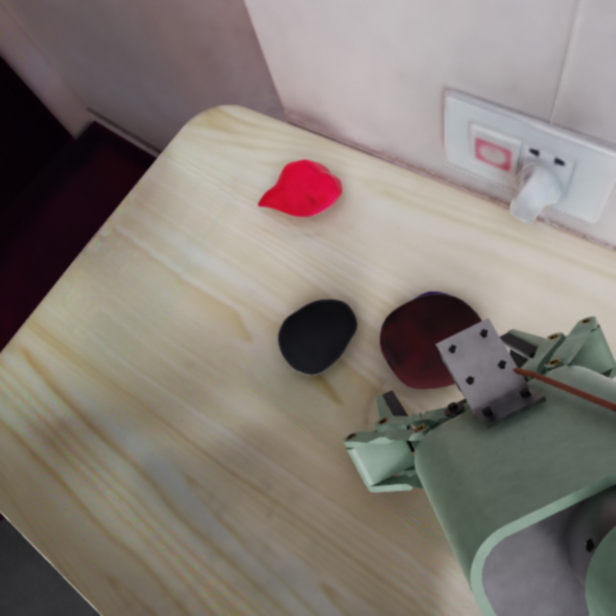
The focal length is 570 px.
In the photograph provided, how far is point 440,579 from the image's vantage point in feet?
1.201

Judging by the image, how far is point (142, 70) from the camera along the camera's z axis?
1.031m

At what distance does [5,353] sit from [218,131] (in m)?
0.286

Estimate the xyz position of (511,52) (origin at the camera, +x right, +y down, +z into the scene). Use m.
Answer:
(0.119, -0.149, 0.331)

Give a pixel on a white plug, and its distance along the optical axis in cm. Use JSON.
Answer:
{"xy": [536, 190], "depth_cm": 38.1}

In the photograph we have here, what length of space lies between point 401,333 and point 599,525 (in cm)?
25.1

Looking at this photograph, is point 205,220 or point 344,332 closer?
point 344,332

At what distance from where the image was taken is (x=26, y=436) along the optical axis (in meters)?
0.476

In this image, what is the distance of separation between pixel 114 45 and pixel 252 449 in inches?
34.71

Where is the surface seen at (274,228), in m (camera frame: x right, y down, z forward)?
(-0.029, -0.069, 0.496)

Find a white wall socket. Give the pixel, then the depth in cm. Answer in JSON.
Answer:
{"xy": [488, 135], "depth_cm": 38.6}

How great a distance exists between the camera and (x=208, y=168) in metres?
0.539

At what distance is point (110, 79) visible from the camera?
120.6 cm

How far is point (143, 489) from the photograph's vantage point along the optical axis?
435mm

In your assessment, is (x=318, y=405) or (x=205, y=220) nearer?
(x=318, y=405)

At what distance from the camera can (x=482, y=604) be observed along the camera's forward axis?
0.180m

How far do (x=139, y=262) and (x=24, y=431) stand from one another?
0.173 metres

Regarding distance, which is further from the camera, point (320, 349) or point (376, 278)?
point (376, 278)

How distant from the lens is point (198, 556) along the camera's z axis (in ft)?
1.333
